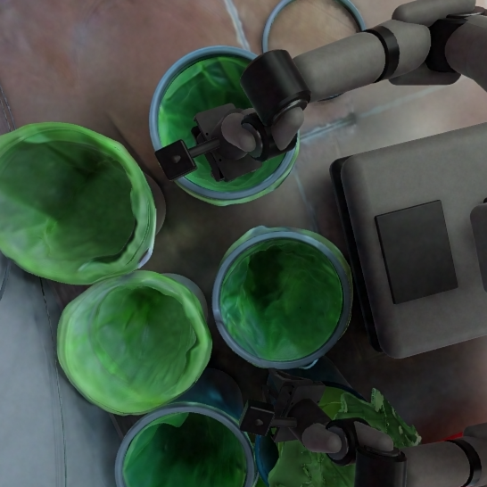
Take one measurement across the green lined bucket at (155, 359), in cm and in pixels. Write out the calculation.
Real size ~ 28.2 cm
Edges: (61, 367), (206, 320)
Size in pixels = sqrt((206 - 61)**2 + (367 - 320)**2) = 152 px
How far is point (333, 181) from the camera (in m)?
0.945
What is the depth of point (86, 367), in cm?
76.2
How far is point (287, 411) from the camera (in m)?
0.609
